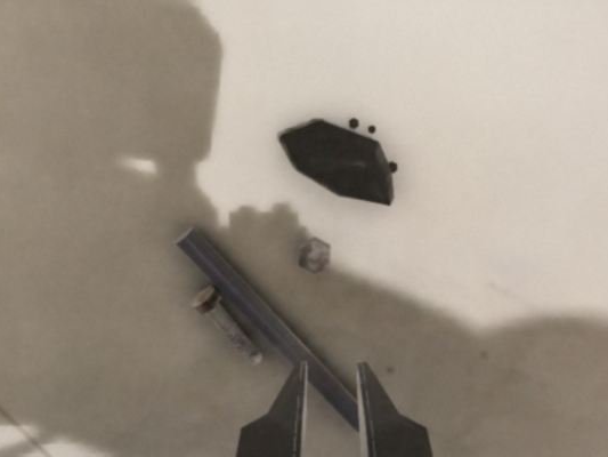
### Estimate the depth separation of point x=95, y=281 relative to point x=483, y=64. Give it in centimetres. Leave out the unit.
3.4

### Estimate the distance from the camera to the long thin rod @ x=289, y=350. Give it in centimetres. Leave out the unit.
21.7

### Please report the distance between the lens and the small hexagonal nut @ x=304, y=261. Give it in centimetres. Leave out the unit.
20.7

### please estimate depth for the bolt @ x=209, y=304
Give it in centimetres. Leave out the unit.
20.9

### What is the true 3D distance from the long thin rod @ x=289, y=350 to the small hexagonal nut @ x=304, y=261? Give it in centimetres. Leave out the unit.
3.4

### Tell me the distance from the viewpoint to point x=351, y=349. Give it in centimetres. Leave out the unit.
22.6

